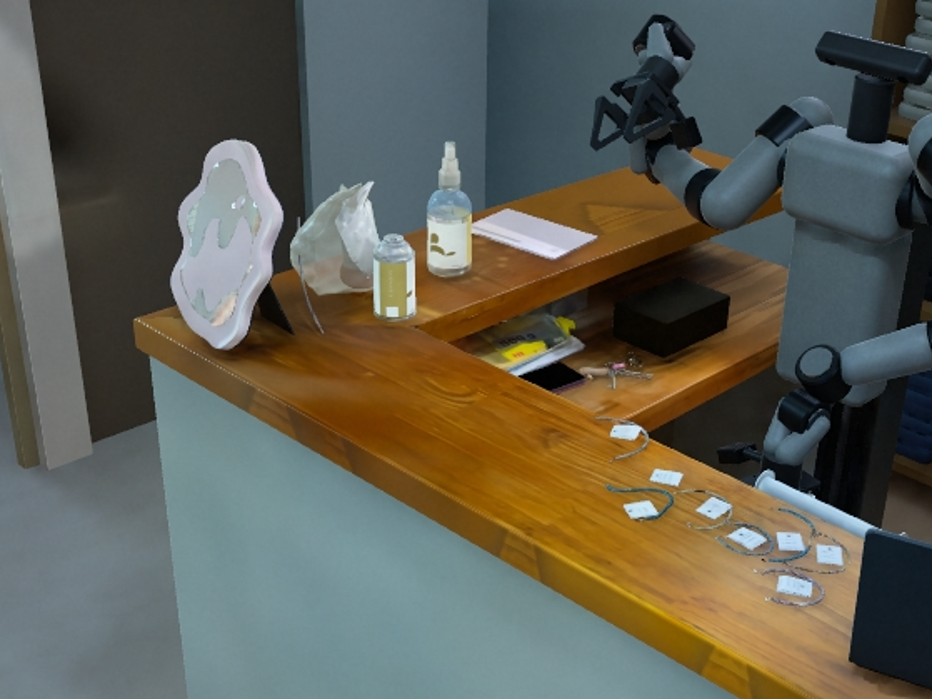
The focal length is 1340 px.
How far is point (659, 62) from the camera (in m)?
1.918
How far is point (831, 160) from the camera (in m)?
1.942
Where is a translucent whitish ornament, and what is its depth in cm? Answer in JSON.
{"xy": [350, 241], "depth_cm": 203.4}
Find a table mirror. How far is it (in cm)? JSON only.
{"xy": [222, 236], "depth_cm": 191.0}
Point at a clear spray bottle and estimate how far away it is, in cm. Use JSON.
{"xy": [444, 251], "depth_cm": 219.1}
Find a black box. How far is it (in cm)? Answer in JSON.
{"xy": [661, 311], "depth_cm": 247.3}
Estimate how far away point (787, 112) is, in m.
2.055
